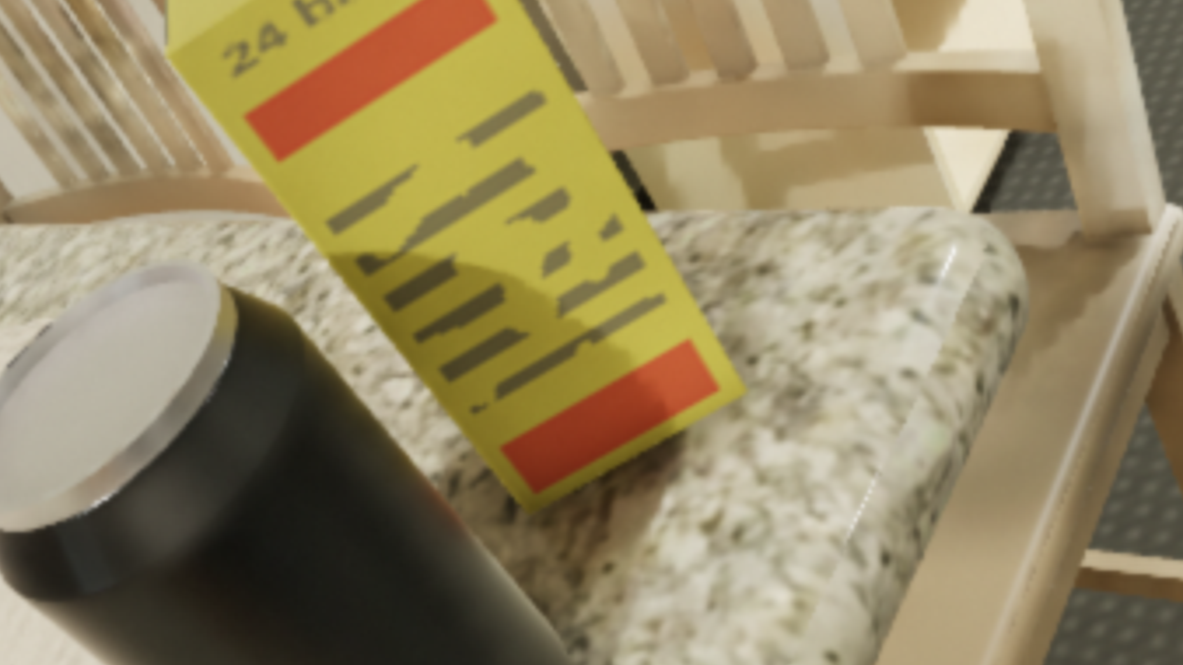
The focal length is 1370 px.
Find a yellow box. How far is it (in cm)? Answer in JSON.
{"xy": [418, 68], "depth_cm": 25.9}
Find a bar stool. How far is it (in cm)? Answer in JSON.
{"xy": [1076, 348], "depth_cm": 64.6}
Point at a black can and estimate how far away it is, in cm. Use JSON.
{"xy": [197, 390], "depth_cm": 20.9}
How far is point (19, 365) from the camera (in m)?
0.245
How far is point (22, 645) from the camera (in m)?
0.403
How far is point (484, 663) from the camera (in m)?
0.251
